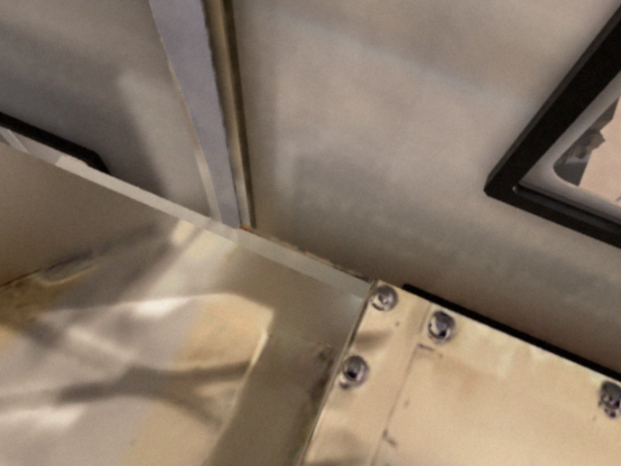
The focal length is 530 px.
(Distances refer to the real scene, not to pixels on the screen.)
[request] Please give distance of point (148, 44) from point (3, 228). Round it.
[reply] Just about 14 cm.
[request] Distance of point (284, 256) from the lens? Round it.
[reply] Depth: 29 cm.
[request] Let me know the depth of point (498, 383). Round it.
[reply] About 24 cm.
[request] I need to know which is nearer the camera, point (3, 228) or point (387, 437).
[reply] Going with point (387, 437).
